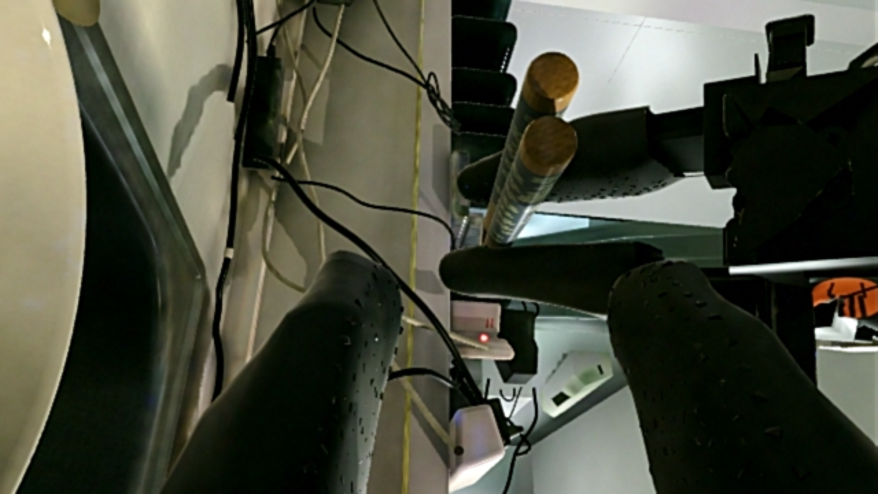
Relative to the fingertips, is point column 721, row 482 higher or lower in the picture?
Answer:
Lower
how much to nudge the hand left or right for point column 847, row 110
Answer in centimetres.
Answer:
6.2 cm to the right
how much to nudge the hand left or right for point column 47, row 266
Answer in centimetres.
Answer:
12.2 cm to the left
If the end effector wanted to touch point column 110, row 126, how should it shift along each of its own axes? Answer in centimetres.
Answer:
21.2 cm to the left, 6.8 cm down and 25.1 cm forward
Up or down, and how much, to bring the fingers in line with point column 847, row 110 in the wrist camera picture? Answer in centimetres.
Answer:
2.2 cm up
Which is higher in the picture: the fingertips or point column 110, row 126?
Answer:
Point column 110, row 126
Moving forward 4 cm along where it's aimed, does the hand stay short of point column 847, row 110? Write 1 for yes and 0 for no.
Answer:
0
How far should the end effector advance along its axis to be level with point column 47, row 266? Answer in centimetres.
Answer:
Approximately 5.3 cm
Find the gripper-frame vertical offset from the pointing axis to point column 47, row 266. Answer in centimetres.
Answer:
3.6 cm down
